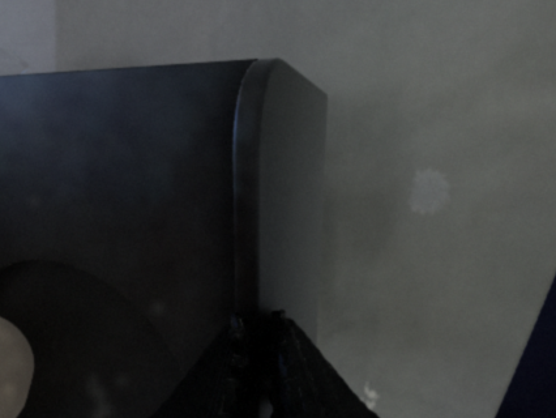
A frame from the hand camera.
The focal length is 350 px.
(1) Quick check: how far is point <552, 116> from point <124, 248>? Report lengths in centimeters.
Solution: About 19.3 cm.
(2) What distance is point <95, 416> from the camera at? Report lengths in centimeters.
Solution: About 10.2 cm.
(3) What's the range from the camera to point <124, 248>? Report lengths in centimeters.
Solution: About 8.4 cm.
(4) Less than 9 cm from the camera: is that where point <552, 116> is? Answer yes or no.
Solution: No.
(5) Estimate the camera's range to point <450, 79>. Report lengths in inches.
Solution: About 7.0 in.
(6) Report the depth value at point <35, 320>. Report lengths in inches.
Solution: About 3.9 in.
